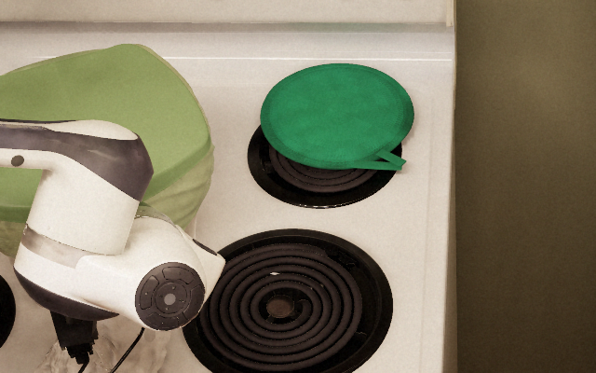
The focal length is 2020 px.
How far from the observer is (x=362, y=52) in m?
2.616

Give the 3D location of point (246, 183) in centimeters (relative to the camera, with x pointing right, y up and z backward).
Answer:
(-6.4, 0.4, -249.5)

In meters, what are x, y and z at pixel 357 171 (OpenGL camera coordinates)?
(0.073, 0.019, -2.480)

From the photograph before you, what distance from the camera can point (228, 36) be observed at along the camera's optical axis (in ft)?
8.595

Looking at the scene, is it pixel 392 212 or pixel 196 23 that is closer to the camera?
pixel 392 212

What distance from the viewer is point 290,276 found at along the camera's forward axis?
2371mm

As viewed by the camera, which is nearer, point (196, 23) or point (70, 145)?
point (70, 145)

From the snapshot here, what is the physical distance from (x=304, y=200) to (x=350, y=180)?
0.062 metres

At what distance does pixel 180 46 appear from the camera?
2637 millimetres

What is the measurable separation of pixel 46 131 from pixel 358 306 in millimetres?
593

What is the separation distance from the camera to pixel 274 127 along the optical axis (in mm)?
2529

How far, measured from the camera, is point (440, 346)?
2291 millimetres

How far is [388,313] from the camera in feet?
7.648

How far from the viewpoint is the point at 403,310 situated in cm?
233.8

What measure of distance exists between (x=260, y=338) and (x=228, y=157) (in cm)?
30.7

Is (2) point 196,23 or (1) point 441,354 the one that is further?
(2) point 196,23

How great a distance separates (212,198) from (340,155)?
16.6 centimetres
